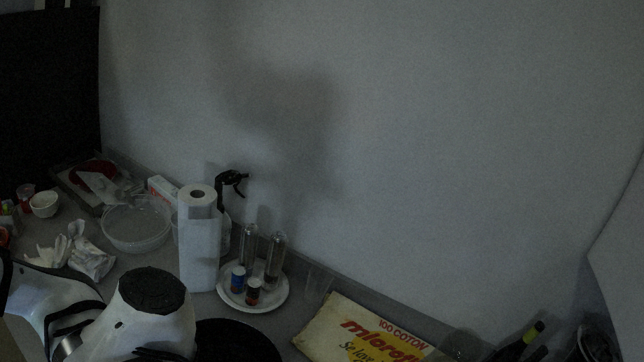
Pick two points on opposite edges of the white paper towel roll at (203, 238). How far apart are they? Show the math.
True size ≈ 11.4 cm
Edge pixels: (178, 238), (221, 238)
Apparent size = 221 - 178 = 43 px
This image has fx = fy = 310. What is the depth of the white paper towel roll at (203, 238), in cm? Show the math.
Distance from the camera = focal length · true size / apparent size = 310 · 11.4 / 43 = 82.2 cm
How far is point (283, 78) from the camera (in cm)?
76.8
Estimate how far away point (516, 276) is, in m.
0.63
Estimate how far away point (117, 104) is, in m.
1.20
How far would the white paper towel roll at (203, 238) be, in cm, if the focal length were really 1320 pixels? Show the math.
Distance from the camera = focal length · true size / apparent size = 1320 · 11.4 / 43 = 350.0 cm
